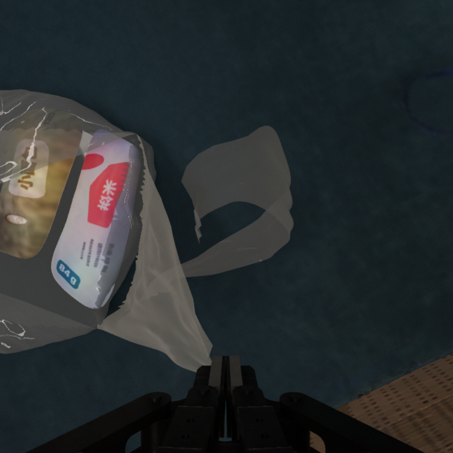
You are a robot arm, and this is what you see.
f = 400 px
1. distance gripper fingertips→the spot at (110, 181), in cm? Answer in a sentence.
Measured at the fingertips, my distance to the spot at (110, 181) is 26.6 centimetres.
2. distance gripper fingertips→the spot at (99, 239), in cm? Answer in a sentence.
Measured at the fingertips, my distance to the spot at (99, 239) is 24.8 centimetres.
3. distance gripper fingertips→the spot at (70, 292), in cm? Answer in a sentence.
Measured at the fingertips, my distance to the spot at (70, 292) is 27.8 centimetres.
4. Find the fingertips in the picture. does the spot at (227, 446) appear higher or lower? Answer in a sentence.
In the picture, the spot at (227, 446) appears lower than the fingertips.
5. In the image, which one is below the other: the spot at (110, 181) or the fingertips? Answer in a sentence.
In the image, the fingertips are below the spot at (110, 181).
